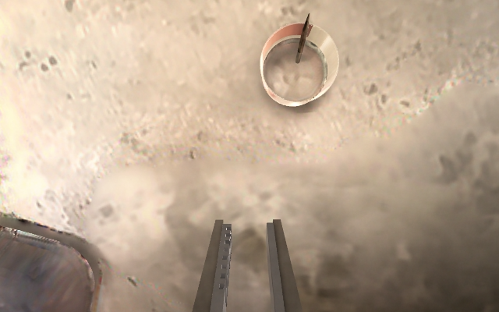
To point the jaws dead-on at the clear cup at (x=280, y=72), how much should they move horizontally and vertically in the gripper frame? In inches, please. Digits only. Use signs: + is right and up.
1.1, 2.2

Say whether I should move up or down, in my camera's view, to point at point (x=15, y=58).
up

My hand camera: how far up or down to point (x=47, y=73) from my aim? In inches, please. Digits only. Positive means up.
2.0

